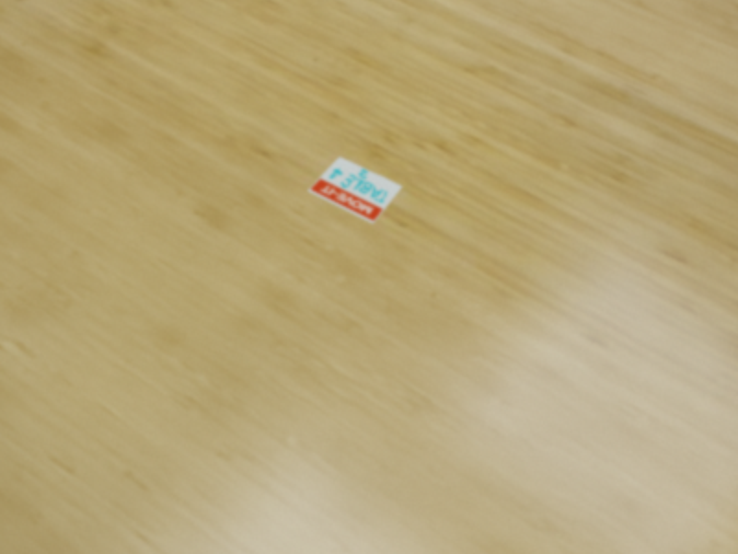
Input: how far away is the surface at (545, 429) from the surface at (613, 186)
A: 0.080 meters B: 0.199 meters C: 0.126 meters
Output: B
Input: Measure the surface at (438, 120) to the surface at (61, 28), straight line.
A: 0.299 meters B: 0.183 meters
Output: A
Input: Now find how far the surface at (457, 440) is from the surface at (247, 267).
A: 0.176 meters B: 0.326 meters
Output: A
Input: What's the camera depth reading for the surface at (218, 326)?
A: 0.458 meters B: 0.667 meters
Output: B
